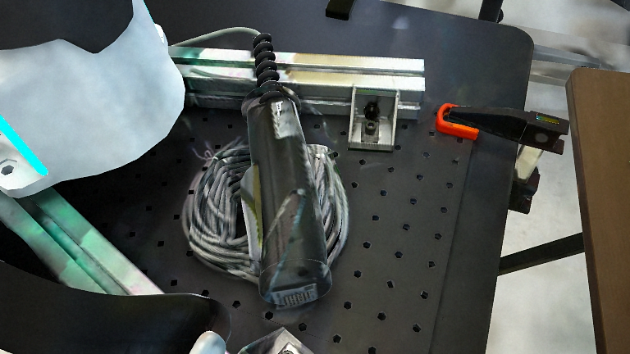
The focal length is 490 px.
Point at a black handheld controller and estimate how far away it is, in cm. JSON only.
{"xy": [291, 259], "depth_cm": 31.9}
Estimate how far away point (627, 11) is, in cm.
170.4
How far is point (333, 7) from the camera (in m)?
0.554
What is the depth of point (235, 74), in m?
0.433
